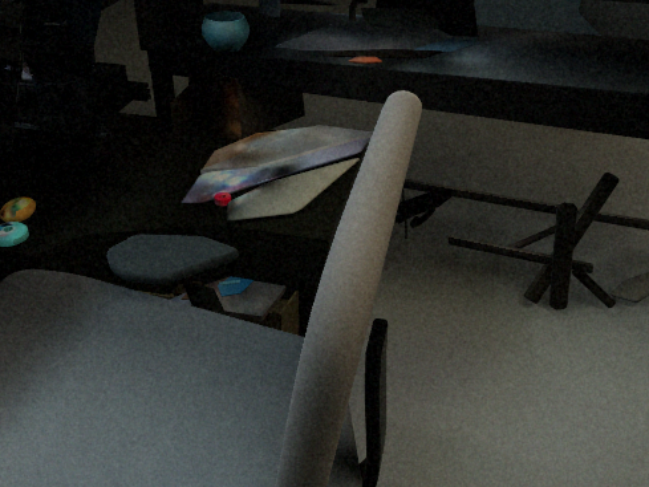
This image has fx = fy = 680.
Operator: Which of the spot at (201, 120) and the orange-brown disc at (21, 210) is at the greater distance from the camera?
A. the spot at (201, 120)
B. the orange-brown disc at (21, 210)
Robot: A.
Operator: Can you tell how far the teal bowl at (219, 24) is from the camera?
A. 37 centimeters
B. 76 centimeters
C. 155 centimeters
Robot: C.
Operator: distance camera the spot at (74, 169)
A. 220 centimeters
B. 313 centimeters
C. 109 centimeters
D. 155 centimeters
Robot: D.
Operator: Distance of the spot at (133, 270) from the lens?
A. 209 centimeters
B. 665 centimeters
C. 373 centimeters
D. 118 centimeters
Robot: D.
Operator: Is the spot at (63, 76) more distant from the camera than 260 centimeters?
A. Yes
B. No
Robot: B.
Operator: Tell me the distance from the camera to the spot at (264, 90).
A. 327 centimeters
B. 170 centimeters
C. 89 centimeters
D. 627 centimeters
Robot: B.
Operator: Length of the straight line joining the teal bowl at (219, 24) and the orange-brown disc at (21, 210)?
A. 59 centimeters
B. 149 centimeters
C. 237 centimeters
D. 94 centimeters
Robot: A.
